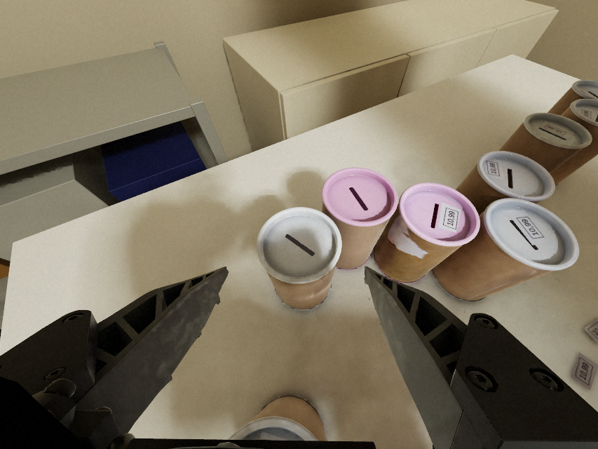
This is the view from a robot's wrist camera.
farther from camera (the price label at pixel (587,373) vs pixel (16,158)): pixel (16,158)
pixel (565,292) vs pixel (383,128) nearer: pixel (565,292)
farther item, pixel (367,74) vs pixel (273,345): pixel (367,74)
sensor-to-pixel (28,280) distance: 0.297 meters
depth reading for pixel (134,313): 0.086 meters
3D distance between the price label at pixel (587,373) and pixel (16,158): 0.913 meters
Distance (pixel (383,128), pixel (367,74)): 0.331 meters
